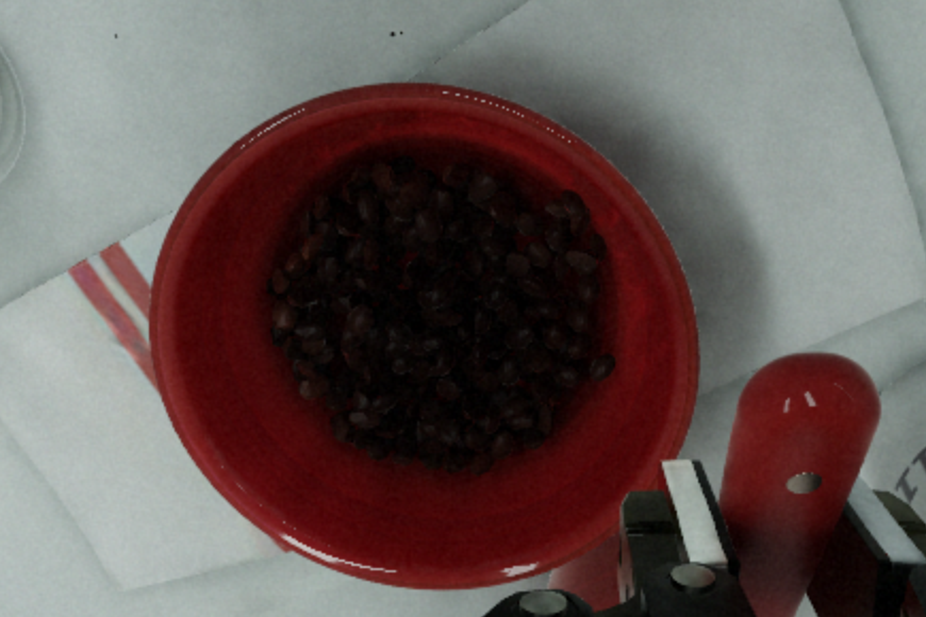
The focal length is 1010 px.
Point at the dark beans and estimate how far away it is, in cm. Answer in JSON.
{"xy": [454, 288], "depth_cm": 33.5}
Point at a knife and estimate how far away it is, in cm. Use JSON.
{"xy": [788, 492], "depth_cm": 13.2}
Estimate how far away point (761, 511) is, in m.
0.137
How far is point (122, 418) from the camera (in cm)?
38.2
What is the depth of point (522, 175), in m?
0.322
